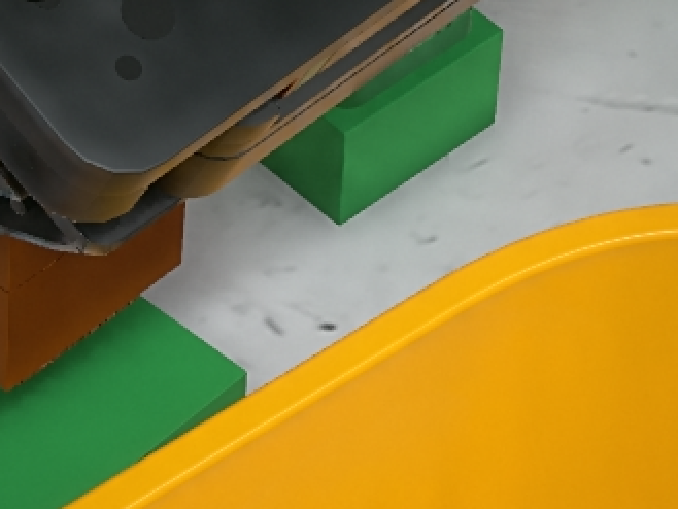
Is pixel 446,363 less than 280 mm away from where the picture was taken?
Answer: Nope.
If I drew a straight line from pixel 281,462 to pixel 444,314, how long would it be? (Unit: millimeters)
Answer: Approximately 28 mm.
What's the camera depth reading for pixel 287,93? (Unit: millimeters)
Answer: Approximately 515 mm.
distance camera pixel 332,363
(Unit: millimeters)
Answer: Approximately 582 mm.
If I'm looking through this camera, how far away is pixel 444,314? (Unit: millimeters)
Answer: Approximately 589 mm.
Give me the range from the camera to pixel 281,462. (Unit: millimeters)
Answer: Approximately 581 mm.
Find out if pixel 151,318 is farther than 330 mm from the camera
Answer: Yep.
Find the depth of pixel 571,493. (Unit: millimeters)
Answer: Approximately 625 mm.
